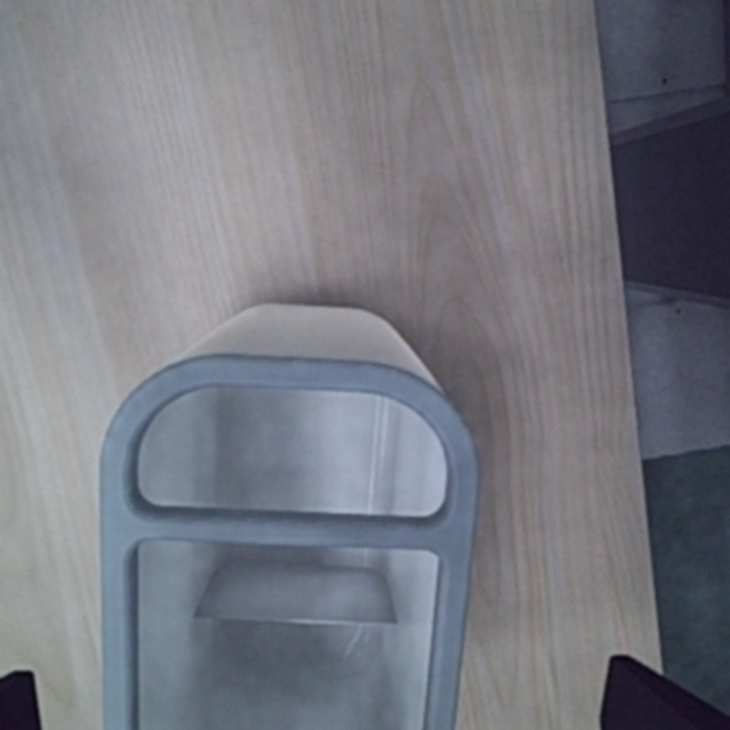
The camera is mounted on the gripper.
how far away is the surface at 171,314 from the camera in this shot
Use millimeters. around 241 millimeters
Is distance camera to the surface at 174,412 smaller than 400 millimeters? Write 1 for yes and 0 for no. 1
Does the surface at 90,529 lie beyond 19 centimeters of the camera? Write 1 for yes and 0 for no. 1
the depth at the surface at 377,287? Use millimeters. around 242 millimeters
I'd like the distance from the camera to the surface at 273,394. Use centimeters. around 24.6 centimeters
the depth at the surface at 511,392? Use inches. around 9.9 inches
